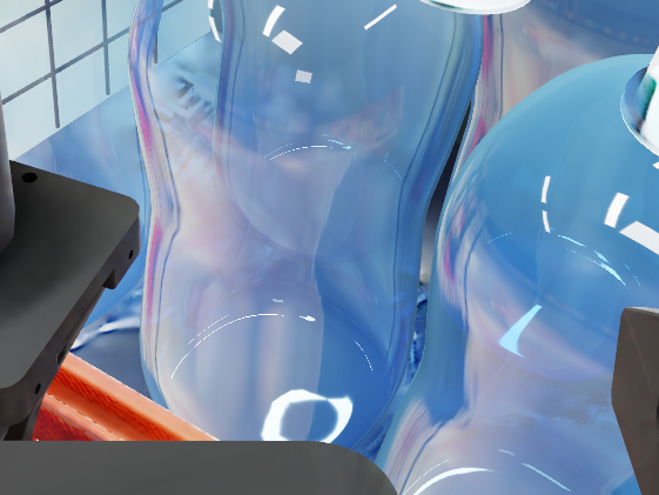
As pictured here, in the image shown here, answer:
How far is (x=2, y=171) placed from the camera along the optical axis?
0.239 meters

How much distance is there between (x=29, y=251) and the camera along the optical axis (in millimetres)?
250

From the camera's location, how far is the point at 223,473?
6.3 centimetres

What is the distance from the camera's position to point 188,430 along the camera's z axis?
1.311ft

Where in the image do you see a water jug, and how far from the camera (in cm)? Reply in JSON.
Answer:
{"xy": [309, 175], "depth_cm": 38.8}

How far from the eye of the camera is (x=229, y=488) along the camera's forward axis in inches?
2.44

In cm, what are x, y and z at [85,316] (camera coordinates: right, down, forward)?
(-6.3, 1.8, 28.1)

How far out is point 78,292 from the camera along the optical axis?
9.55 inches

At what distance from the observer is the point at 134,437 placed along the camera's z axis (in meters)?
0.408

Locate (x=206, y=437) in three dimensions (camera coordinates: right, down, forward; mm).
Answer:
(-45, 69, 398)

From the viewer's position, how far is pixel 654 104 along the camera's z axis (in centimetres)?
31.7
